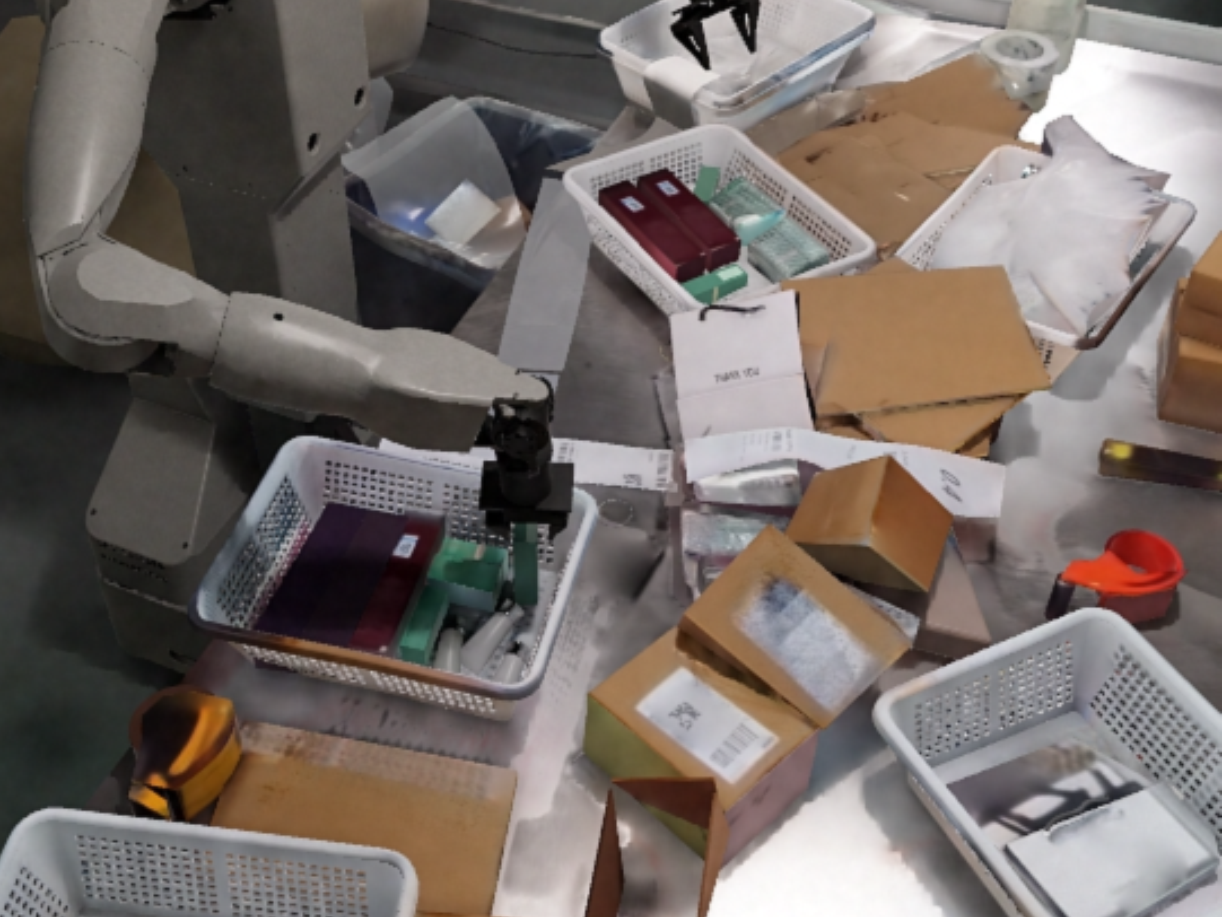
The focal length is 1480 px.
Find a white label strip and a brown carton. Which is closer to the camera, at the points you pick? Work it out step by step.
White label strip: pixel (940, 468), depth ≈ 175.7 cm
Brown carton: pixel (796, 622), depth ≈ 153.2 cm
Compare the depths: 153.2 < 175.7
Closer: brown carton
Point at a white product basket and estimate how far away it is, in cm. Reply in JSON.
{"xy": [315, 455], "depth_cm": 182.1}
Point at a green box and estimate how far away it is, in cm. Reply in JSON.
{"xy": [520, 579], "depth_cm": 172.9}
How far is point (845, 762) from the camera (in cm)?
159.1
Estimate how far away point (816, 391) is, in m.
1.849
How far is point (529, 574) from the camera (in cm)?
172.4
